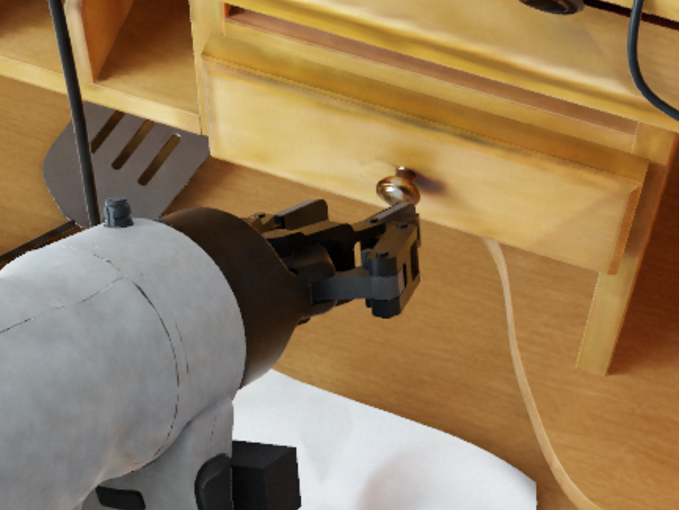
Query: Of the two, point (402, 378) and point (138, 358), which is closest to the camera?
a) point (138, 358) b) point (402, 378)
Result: a)
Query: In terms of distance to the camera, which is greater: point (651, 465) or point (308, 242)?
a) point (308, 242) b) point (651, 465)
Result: b)
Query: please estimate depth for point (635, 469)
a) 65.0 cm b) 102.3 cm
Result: b)
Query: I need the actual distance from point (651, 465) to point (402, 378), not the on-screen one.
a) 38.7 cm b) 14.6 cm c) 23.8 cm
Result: b)
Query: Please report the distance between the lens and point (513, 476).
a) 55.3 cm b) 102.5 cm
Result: b)
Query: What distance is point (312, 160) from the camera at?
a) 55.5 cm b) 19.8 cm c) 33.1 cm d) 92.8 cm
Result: d)
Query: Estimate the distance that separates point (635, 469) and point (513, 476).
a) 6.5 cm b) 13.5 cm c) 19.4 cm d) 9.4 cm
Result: a)
